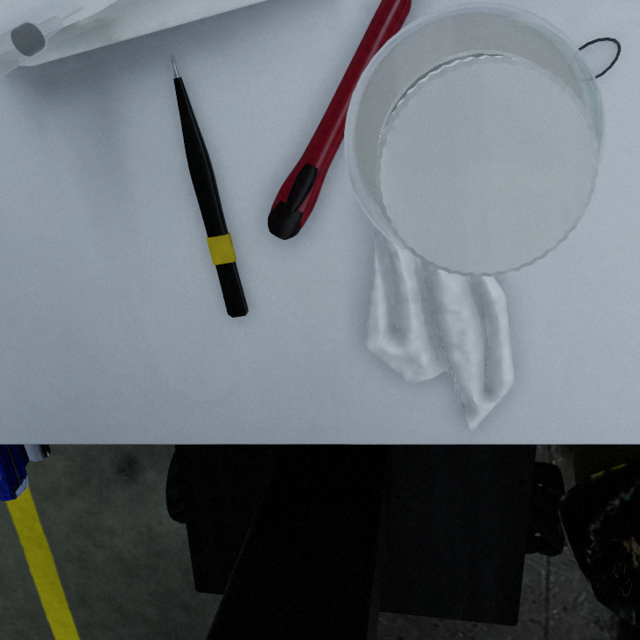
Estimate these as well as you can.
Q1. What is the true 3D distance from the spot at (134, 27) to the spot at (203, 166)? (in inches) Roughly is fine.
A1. ~3 in

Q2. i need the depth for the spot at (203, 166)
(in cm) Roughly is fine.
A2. ~30 cm

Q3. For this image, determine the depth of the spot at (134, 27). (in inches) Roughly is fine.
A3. ~11 in

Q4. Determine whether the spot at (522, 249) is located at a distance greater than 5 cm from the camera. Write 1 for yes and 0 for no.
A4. 1

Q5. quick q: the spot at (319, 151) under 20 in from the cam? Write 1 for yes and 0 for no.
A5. 1

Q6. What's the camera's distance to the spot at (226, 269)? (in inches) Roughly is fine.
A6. ~13 in

